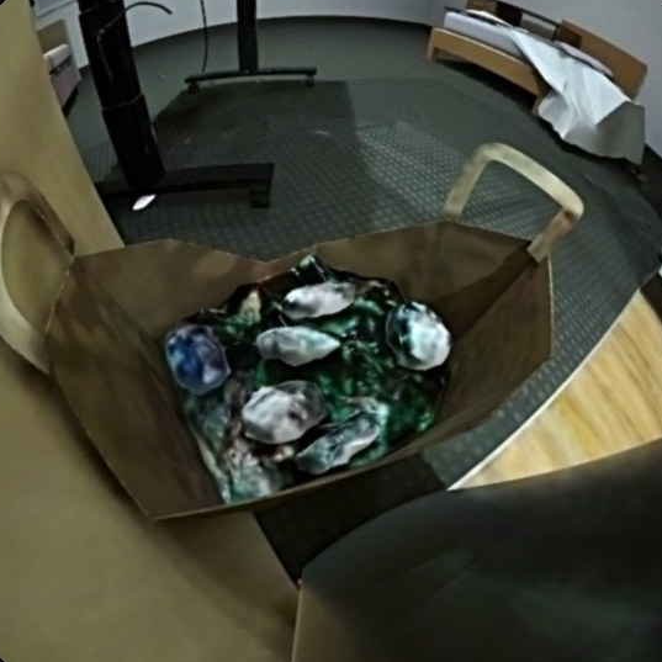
Operator: what is distance of the point at [464, 364] to the camera
Give it in inches.
Robot: Depth: 10.9 inches.
Operator: Guess how far the point at [528, 594] is from the lens. Give it in inches.
Robot: Its depth is about 2.6 inches.
Operator: The point at [370, 287] and the point at [245, 89]: distance in inches?
Robot: About 54.1 inches.
Operator: Taking depth into account, what's the distance between the point at [528, 594] and the point at [464, 364] in inches?
Robot: approx 8.9 inches
Operator: How far is the point at [245, 89] from me, looking through this camera in inches?
Robot: That's 44.6 inches.
Operator: What's the camera's distance to the point at [370, 287] in inches?
Robot: Around 13.7 inches.
